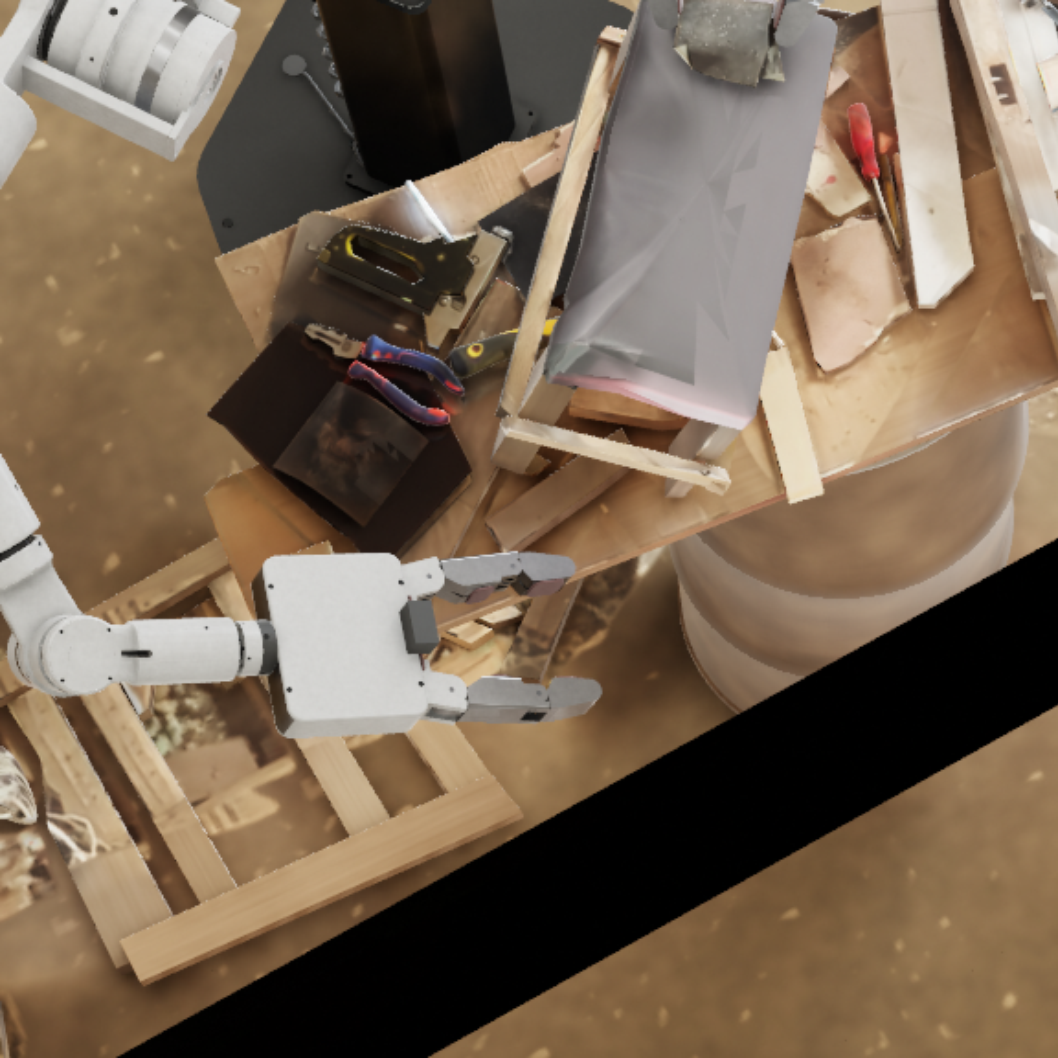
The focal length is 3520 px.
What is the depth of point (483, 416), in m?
3.334
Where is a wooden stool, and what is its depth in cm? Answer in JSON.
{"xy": [680, 291], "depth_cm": 305.6}
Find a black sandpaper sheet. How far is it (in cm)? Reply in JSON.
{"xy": [338, 461], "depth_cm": 329.4}
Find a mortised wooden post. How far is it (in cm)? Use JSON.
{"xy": [1042, 234], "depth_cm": 329.4}
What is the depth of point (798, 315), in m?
3.368
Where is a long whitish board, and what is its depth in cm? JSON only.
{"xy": [946, 243], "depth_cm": 336.2}
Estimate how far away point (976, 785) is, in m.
4.183
